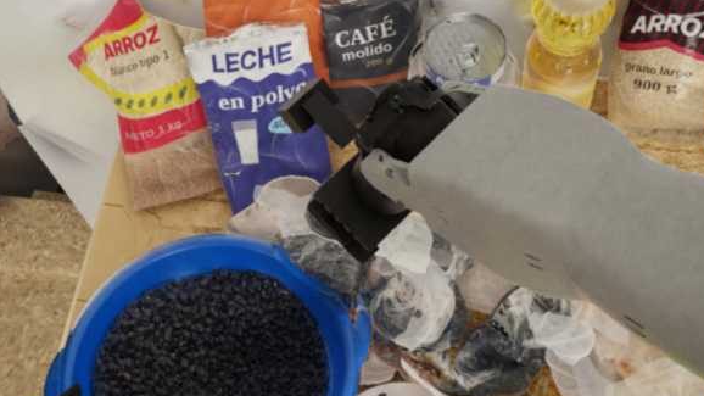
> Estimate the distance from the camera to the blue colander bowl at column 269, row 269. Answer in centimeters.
95.2 cm.
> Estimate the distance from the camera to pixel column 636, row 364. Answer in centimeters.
89.1 cm.
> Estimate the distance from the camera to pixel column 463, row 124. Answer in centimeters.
63.4 cm.
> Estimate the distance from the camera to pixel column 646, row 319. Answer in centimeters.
53.0 cm.
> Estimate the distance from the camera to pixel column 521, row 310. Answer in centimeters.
88.6 cm.
